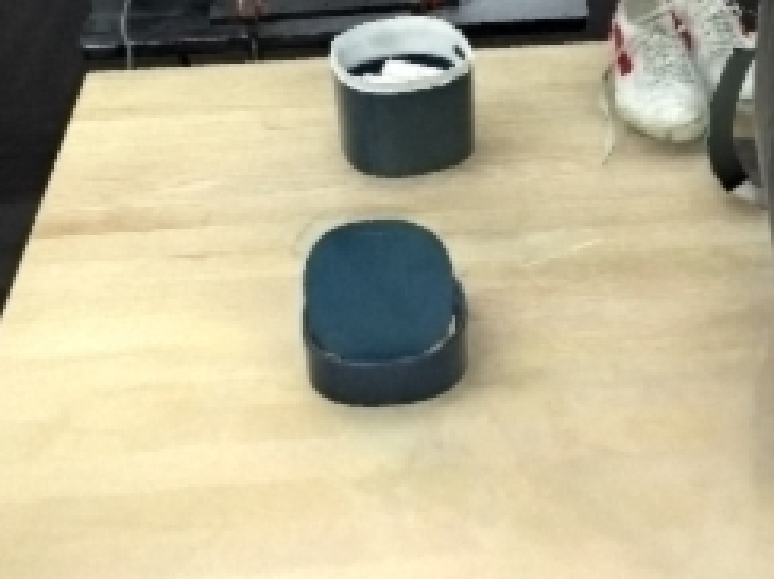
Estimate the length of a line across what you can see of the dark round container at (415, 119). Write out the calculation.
Real span ≈ 13.0 cm
Opposite edges: (338, 122), (473, 122)
Apparent span = 473 - 338 = 135 px
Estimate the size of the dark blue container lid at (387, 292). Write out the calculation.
Real span ≈ 15.1 cm
Opposite edges: (387, 219), (387, 407)
Apparent span = 407 - 219 = 188 px
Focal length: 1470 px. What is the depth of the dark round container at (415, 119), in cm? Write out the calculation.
Depth = focal length · real span / apparent span = 1470 · 13.0 / 135 = 141.6 cm
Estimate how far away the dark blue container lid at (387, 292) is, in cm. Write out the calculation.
Depth = focal length · real span / apparent span = 1470 · 15.1 / 188 = 118.1 cm
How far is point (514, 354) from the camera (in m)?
1.19
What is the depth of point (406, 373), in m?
1.13
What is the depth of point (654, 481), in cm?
106.9
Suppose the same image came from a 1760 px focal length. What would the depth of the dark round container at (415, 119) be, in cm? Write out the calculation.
Depth = focal length · real span / apparent span = 1760 · 13.0 / 135 = 169.5 cm
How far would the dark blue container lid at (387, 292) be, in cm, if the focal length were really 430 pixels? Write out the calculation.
Depth = focal length · real span / apparent span = 430 · 15.1 / 188 = 34.5 cm
